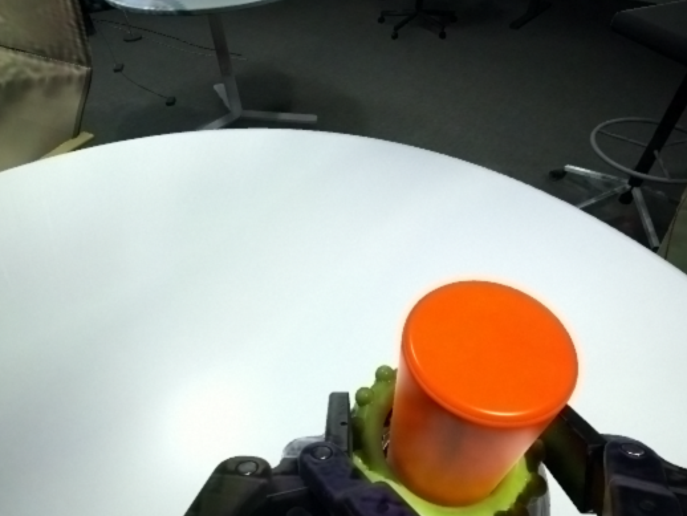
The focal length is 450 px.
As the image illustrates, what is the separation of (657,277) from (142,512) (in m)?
0.414

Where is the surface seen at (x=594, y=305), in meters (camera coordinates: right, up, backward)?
(0.196, -0.038, -0.352)

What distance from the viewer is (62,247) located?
40.6 cm

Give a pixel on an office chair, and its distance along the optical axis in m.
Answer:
[666, 27], 1.497 m

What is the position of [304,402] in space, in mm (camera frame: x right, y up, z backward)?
(-27, -98, -297)

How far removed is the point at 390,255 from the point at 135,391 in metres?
0.227

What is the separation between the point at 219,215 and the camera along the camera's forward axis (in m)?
0.434

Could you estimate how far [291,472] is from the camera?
4.44 inches

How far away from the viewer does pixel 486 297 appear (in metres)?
0.113

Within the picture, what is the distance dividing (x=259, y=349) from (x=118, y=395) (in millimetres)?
101

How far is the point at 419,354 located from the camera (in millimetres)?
102

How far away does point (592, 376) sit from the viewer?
309mm

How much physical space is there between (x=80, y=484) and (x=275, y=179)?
317 millimetres

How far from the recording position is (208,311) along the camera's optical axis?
35.3 cm

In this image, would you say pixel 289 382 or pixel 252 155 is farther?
pixel 252 155

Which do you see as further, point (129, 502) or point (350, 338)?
point (350, 338)

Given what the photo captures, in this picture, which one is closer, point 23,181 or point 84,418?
point 84,418

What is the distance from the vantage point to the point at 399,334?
1.099 ft
